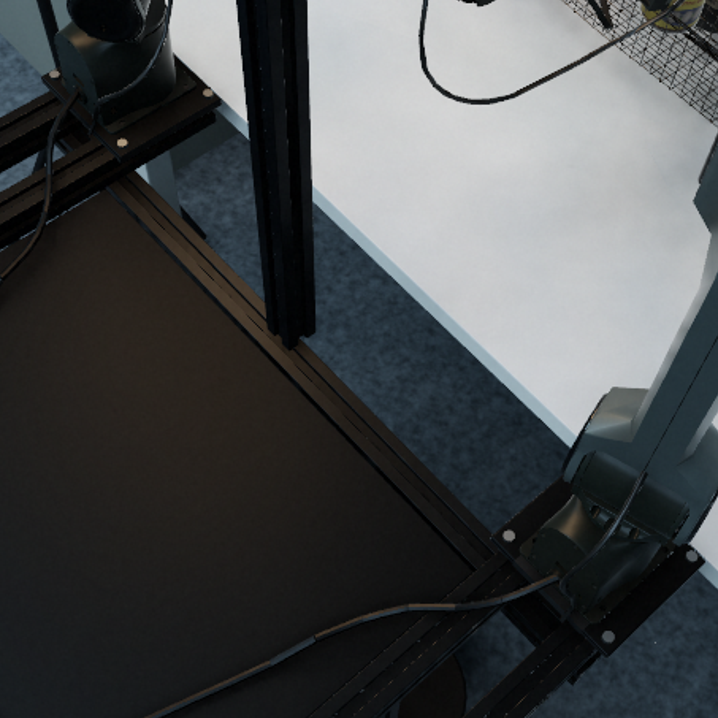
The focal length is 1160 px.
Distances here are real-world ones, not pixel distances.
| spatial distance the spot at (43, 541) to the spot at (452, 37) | 0.625 metres |
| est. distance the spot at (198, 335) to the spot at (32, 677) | 0.305 metres |
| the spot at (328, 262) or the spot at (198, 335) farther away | the spot at (328, 262) |
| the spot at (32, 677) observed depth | 0.846 metres |
